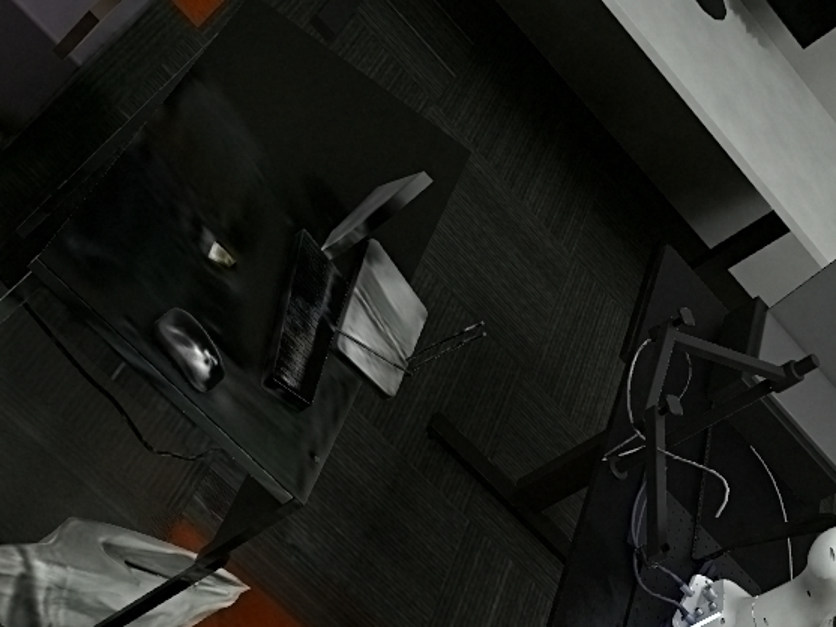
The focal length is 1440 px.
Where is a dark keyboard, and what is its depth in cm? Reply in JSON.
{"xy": [317, 285], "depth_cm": 214.1}
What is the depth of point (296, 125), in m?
2.326
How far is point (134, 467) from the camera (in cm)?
276.7
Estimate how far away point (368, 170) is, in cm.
242.2
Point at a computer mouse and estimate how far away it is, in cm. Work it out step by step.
Position in the image: (197, 360)
Opposite edges: (163, 315), (218, 382)
Size in pixels = sqrt((218 - 163)^2 + (382 - 315)^2) = 87 px
Real size: about 11.4 cm
Depth = focal length * real size / size in pixels = 1440 * 11.4 / 87 = 188.7 cm
